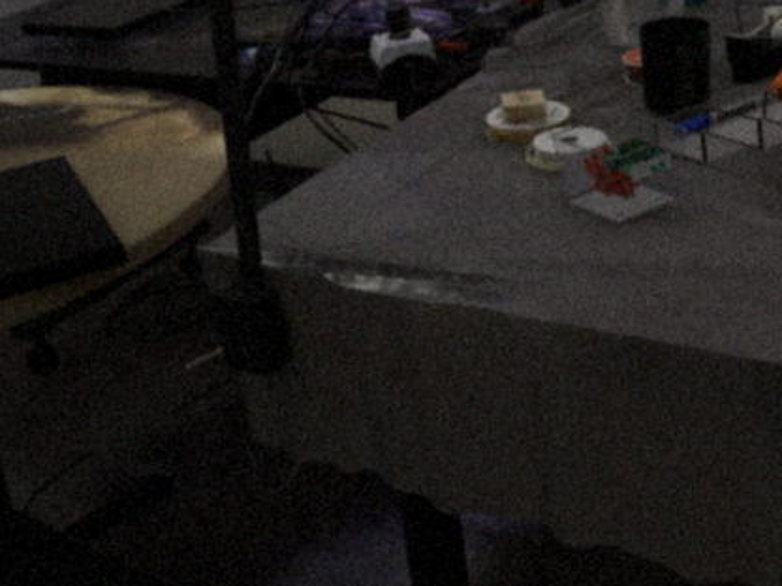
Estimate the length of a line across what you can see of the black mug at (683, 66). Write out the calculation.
Real span ≈ 7.8 cm
Edge pixels: (641, 66), (710, 66)
Span in pixels = 710 − 641 = 69 px
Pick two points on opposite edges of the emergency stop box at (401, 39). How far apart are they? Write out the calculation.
Real span ≈ 8.3 cm
Edge pixels: (370, 46), (427, 35)
Span in pixels = √((427 − 370)² + (46 − 35)²) = 58 px
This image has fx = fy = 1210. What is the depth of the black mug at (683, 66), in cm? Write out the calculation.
Depth = focal length × real span ÷ span in pixels = 1210 × 7.8 ÷ 69 = 136.8 cm
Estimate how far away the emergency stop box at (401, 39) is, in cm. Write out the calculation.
Depth = focal length × real span ÷ span in pixels = 1210 × 8.3 ÷ 58 = 173.2 cm
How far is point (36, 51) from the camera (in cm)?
215.7
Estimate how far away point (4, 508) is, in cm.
134.3
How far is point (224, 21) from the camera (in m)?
1.111
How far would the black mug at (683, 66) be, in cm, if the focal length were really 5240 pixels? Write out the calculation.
Depth = focal length × real span ÷ span in pixels = 5240 × 7.8 ÷ 69 = 592.3 cm
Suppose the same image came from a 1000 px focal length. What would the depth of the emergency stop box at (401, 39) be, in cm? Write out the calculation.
Depth = focal length × real span ÷ span in pixels = 1000 × 8.3 ÷ 58 = 143.1 cm
